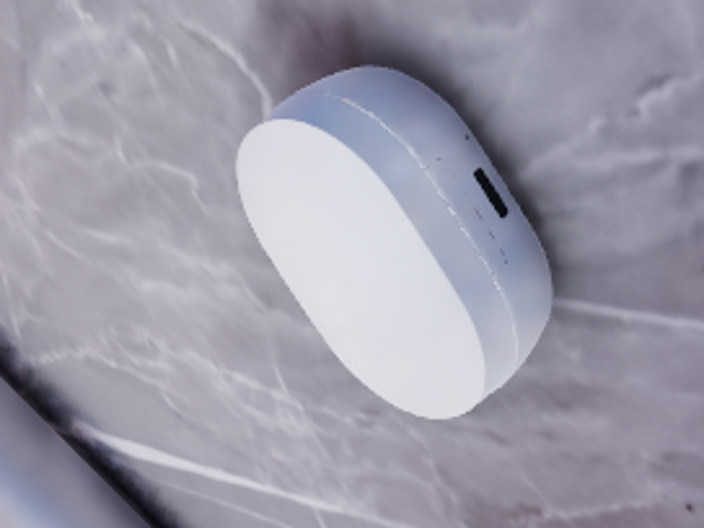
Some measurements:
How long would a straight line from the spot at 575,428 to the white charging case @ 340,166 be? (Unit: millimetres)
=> 73mm.
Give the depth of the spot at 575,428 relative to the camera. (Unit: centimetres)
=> 35.5cm.
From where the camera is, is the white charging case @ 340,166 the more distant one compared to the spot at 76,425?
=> No.
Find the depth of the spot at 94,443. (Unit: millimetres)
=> 487mm.
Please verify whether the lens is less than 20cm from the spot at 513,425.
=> No.
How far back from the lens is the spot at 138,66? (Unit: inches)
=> 15.1in.
